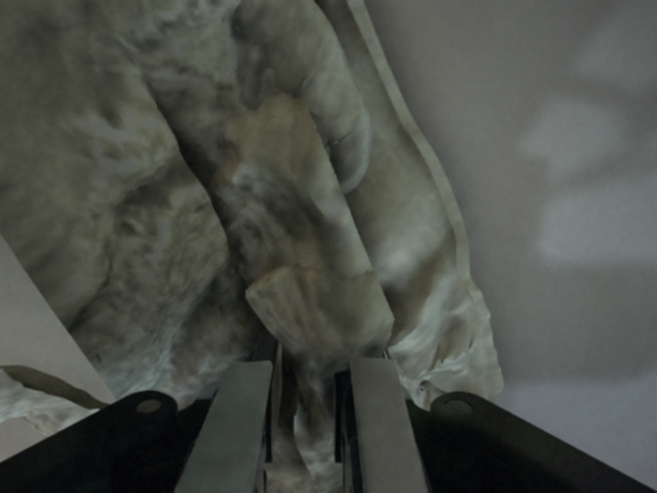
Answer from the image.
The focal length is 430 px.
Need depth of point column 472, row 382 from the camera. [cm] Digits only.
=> 14.9
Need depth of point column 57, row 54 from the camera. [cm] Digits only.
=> 10.0
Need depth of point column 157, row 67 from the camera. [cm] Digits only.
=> 11.2
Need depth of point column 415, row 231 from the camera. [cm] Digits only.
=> 12.5
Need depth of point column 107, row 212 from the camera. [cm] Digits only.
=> 10.0
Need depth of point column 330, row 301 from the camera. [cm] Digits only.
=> 11.0
